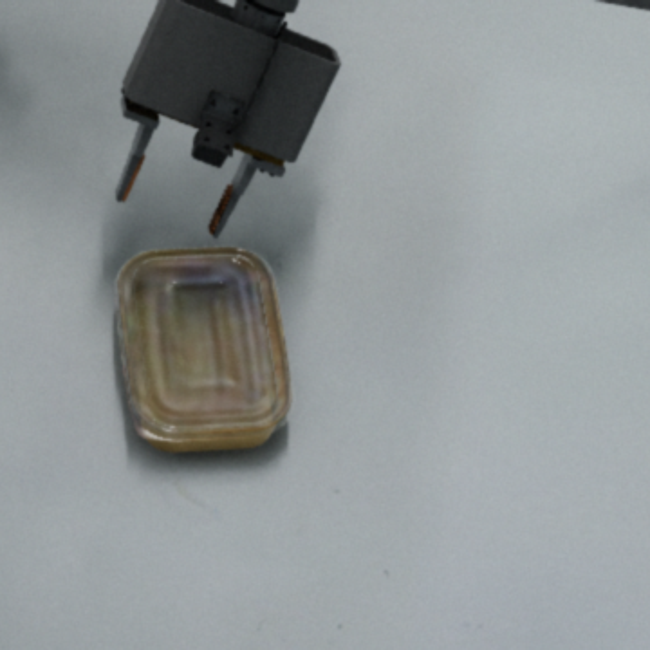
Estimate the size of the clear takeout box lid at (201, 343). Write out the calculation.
Physical size ≈ 12.5 cm
Opposite edges: (121, 353), (285, 333)
Apparent size = √((285 − 121)² + (353 − 333)²) = 165 px
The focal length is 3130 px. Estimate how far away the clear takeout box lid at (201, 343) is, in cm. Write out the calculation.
Distance from the camera = focal length × physical size ÷ apparent size = 3130 × 12.5 ÷ 165 = 237.1 cm
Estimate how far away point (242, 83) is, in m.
2.280
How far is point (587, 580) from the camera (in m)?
2.312
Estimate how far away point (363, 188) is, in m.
2.485
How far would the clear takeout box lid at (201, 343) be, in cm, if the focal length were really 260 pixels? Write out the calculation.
Distance from the camera = focal length × physical size ÷ apparent size = 260 × 12.5 ÷ 165 = 19.7 cm
